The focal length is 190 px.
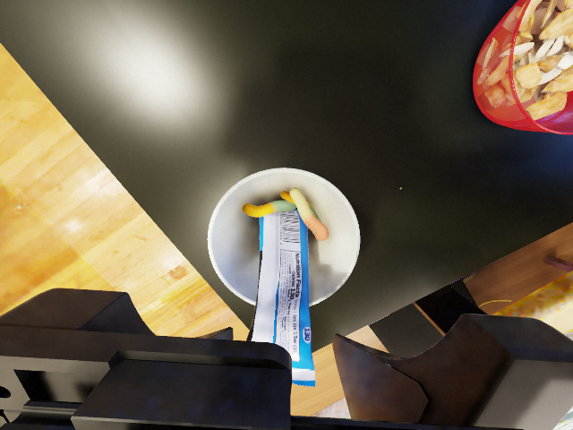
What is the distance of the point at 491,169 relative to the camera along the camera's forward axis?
0.650 feet

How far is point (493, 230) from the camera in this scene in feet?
0.705

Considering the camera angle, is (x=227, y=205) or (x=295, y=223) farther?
(x=295, y=223)

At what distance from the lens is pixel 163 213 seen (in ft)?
0.677

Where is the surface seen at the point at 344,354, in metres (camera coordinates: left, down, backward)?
(-0.035, 0.084, -0.118)

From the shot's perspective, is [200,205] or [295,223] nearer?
[295,223]

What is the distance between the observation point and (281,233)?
0.170 m

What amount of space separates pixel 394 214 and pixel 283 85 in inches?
6.68

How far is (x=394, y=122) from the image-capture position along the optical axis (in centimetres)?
18.6

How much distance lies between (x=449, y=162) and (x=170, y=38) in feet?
0.930

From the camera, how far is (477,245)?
0.719 feet

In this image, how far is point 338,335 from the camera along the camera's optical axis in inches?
5.21

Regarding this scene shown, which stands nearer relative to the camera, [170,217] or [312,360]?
[312,360]

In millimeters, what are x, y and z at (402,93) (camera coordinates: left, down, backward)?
(-107, -112, -180)

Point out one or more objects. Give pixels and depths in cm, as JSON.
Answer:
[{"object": "pink yellow gummy worm", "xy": [316, 224], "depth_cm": 17.5}]

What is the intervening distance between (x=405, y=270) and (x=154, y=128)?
11.98 inches

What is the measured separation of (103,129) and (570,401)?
30.0cm

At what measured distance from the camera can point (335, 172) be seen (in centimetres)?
19.7
